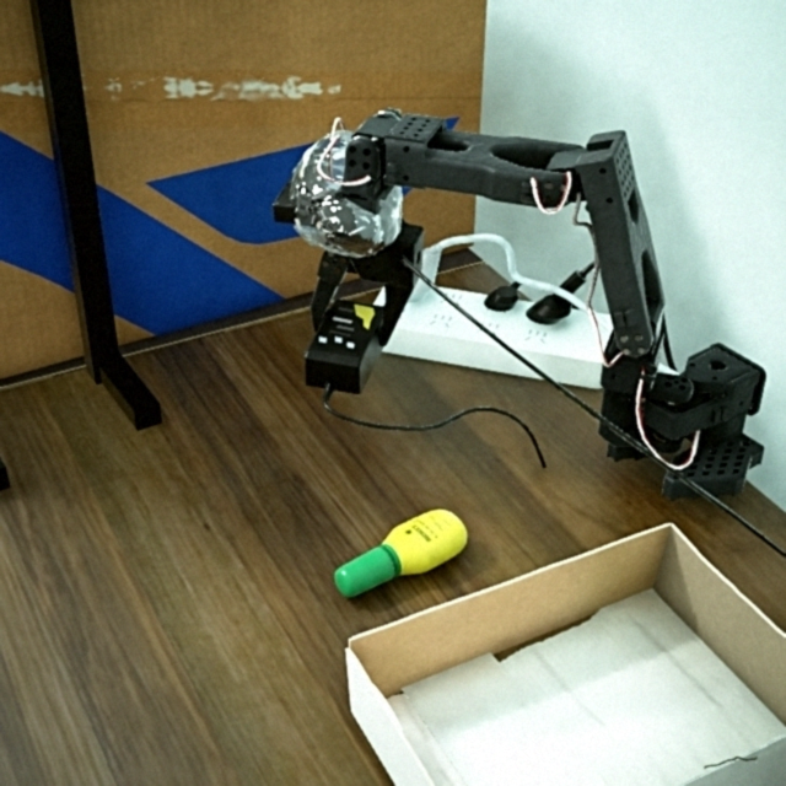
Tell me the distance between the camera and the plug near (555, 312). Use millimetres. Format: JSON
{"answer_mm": 1074}
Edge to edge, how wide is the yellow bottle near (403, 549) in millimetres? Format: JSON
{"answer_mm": 36}
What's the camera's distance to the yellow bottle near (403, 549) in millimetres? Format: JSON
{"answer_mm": 860}
